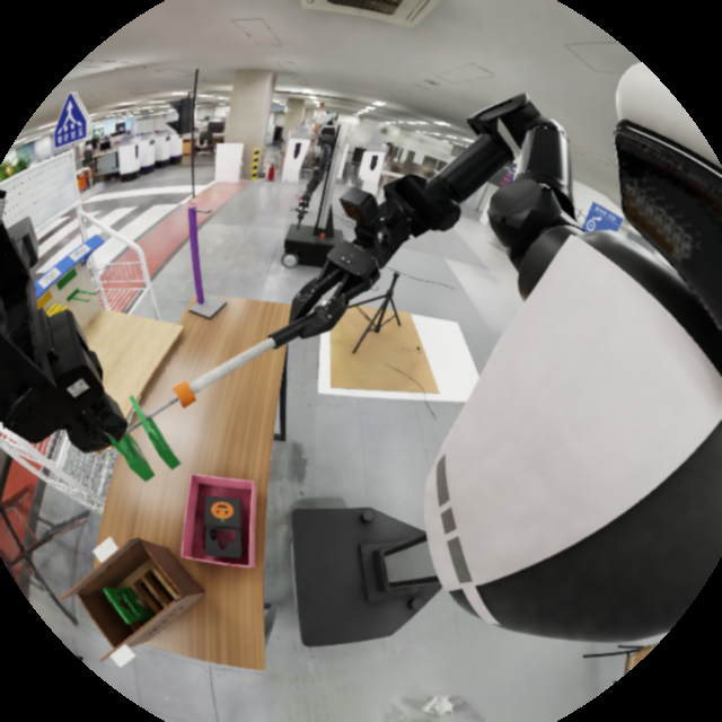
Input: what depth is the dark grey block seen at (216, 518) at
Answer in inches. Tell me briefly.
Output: 15 inches from the camera.
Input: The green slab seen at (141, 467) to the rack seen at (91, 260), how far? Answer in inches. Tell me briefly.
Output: About 36 inches apart.
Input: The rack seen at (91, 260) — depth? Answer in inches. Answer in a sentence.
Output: It's about 25 inches away.
